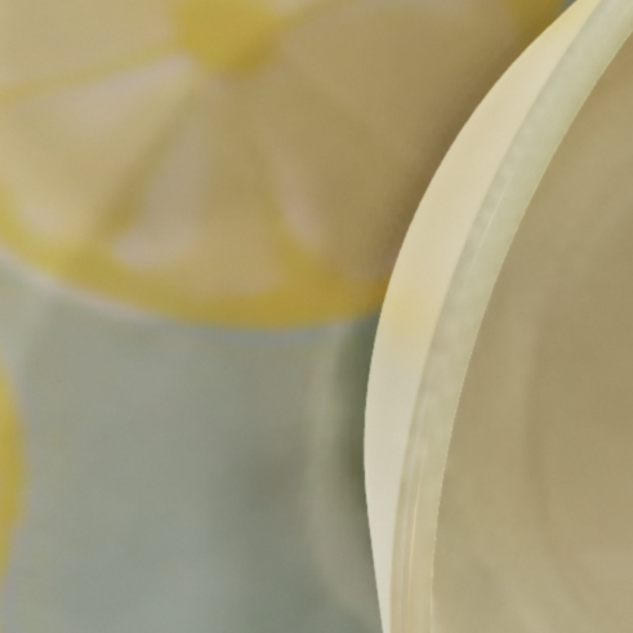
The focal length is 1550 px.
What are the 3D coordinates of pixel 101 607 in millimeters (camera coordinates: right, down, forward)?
(-25, 34, 180)

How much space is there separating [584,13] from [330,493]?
0.267ft

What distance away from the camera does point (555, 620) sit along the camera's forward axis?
0.184 metres

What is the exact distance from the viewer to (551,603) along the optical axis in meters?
0.184

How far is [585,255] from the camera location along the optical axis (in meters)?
0.179

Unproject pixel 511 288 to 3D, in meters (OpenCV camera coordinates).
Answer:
(0.022, -0.003, 0.175)

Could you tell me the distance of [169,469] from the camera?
179 mm

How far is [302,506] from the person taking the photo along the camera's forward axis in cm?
18.3

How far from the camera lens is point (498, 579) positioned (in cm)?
18.0

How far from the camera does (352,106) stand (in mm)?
177

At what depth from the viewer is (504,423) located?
0.586 ft

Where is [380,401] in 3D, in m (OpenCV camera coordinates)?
(0.006, 0.008, 0.144)

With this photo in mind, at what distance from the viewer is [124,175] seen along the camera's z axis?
172 mm

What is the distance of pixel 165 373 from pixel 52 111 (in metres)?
0.031

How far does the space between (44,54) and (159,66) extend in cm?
1.2
